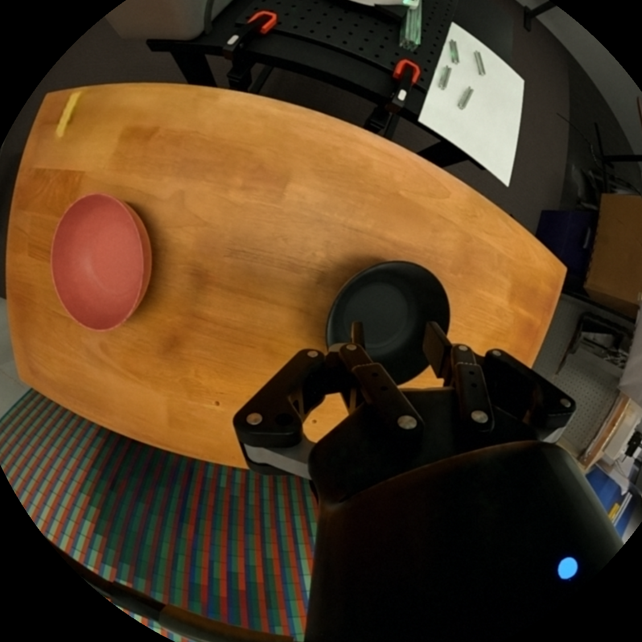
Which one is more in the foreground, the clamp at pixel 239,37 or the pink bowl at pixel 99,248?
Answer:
clamp
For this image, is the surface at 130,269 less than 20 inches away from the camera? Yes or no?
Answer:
yes
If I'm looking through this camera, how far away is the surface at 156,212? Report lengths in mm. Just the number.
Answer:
265
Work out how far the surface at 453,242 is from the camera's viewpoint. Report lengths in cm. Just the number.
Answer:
34.3
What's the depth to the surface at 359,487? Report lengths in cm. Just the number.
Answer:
5.7
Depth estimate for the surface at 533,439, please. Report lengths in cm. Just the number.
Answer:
6.0
